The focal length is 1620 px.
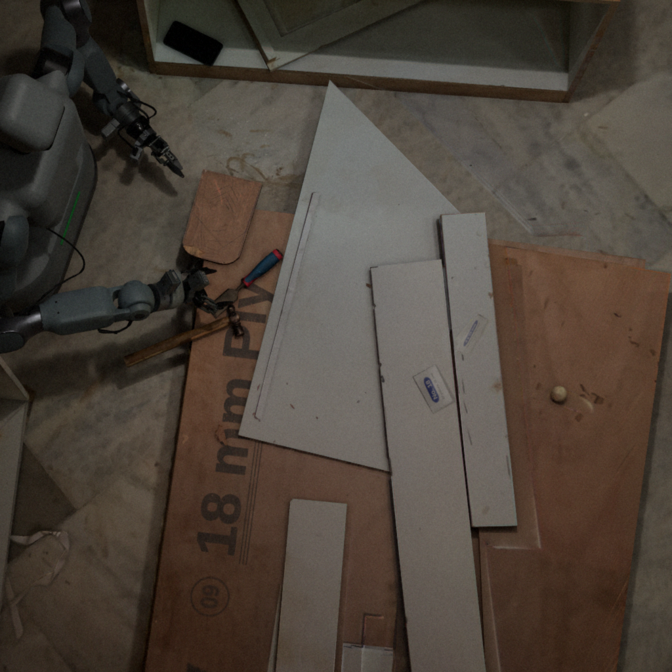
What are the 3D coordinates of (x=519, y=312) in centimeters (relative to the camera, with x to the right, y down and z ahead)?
(50.8, -6.6, 449.6)

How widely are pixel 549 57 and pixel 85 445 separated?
68.66 inches

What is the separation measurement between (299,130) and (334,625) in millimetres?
1448

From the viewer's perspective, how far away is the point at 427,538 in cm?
432.9

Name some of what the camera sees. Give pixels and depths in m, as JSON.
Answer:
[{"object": "chisel", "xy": [254, 275], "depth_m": 4.490}, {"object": "white narrow board", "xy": [473, 384], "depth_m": 4.409}]

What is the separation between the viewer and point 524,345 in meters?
4.475

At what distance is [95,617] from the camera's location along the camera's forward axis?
174.02 inches

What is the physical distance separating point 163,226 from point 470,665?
1.513 metres

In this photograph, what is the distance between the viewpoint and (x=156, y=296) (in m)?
4.243

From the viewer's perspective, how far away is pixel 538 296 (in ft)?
14.795

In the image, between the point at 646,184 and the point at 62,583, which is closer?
the point at 62,583

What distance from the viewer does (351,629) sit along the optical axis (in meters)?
4.307

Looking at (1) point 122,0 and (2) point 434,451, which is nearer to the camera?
(2) point 434,451

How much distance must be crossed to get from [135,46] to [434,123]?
911mm

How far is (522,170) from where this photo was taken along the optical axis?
4.757 m

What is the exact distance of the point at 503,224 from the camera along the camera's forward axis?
15.477 feet

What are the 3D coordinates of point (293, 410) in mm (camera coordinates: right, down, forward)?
(-117, 203, 4419)
